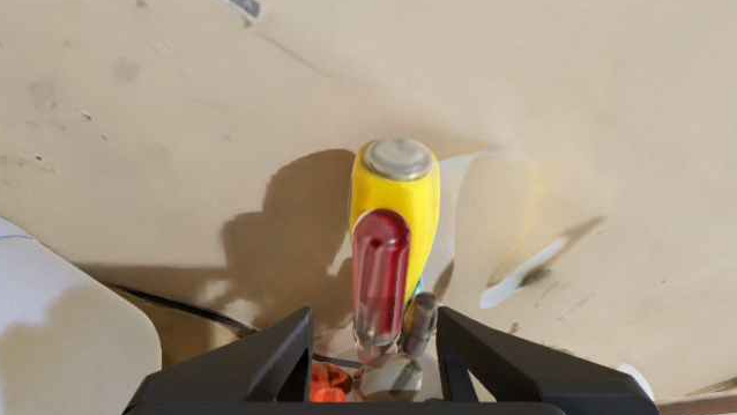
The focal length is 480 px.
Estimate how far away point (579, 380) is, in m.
0.080
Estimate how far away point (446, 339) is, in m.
0.139
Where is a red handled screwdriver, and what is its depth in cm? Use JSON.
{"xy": [379, 244], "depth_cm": 15.2}
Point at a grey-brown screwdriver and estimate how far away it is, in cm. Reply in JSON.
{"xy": [425, 303], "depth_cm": 21.1}
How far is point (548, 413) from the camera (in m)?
0.073
